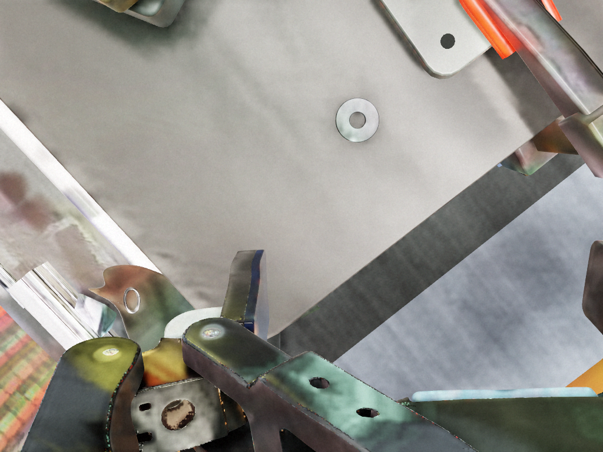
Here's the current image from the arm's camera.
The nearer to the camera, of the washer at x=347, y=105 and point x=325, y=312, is the washer at x=347, y=105.
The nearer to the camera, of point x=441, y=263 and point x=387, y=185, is point x=387, y=185.
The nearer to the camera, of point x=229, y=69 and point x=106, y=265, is point x=229, y=69.
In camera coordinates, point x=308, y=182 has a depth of 10 inches.
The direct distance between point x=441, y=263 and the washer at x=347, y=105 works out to 37 inches.
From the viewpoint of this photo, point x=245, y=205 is 10 inches away.
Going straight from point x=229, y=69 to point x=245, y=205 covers 2 inches.
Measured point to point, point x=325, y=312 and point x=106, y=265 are 17 inches apart.
